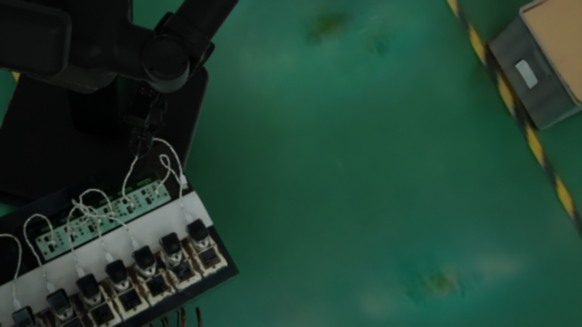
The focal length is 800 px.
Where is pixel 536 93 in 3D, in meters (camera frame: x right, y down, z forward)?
(0.919, -0.263, 2.983)

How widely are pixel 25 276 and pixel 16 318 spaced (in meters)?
0.12

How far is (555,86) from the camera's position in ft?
9.40

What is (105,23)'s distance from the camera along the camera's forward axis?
144.9 cm

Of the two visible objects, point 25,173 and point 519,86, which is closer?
point 25,173

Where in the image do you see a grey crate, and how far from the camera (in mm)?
[520,43], 2946 mm

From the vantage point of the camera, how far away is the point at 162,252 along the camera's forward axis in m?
1.90

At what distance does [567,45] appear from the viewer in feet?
9.39

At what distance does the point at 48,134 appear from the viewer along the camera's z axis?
8.072 ft

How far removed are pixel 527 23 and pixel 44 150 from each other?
1.72 m

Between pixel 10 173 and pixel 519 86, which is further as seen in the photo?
pixel 519 86

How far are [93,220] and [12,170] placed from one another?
2.074 feet

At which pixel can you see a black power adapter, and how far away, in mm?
[197, 233], 1881 mm

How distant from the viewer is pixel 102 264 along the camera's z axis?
1.87 m

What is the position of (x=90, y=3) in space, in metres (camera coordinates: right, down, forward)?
(-0.364, -0.291, 1.448)

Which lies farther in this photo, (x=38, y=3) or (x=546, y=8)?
(x=546, y=8)

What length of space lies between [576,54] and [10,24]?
7.048 ft

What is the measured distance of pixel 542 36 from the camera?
112.33 inches

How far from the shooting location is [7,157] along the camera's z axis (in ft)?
7.93
